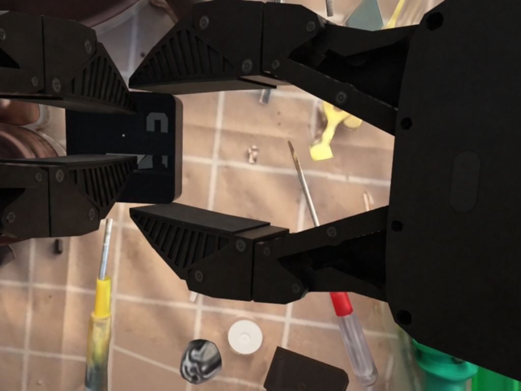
> To grasp the small white disc at [242, 333], what opening width is needed? Measure in m.
Approximately 0.019 metres
> Can you measure the small white disc at [242, 333] to the red collared screwdriver at [350, 322]? Measure in m.
Approximately 0.060 metres
